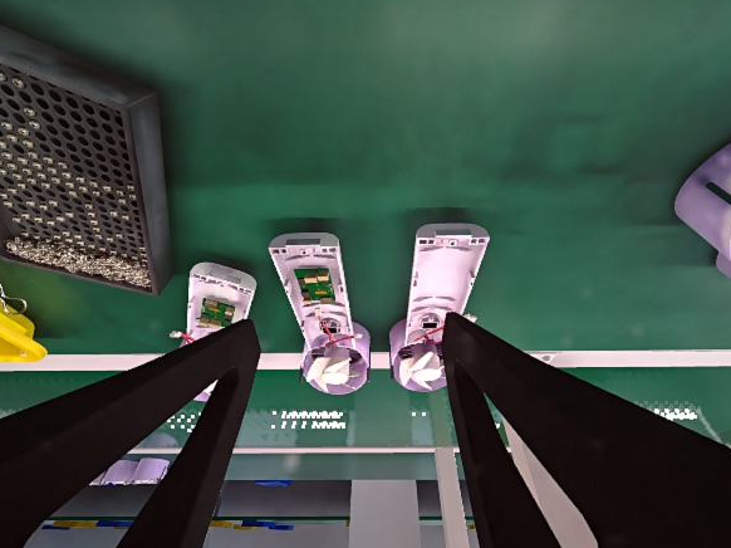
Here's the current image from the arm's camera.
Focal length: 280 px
I'd like to know the vertical offset, gripper frame, from my fingers' line to the white rail seen at (x=670, y=361). In inches, please.
Answer: 7.3in down.
Say how far the tool tip is from the dark grey screw tray seen at (x=118, y=164). In inches, please.
Answer: 6.2in.
Gripper needs to go left or right to reach the fan seen at (x=456, y=268)?
Answer: Right.
Quick one: depth of the fan seen at (x=456, y=268) (inches)?
Answer: 7.6in.
Check: the green circuit board seen at (x=315, y=289) lies to the left of the end effector? (Y/N)
Answer: Y.
Which gripper-frame move puts the fingers right at point (x=415, y=82) (inches)?
Answer: 1.0in to the right / 2.8in up / 3.5in forward.
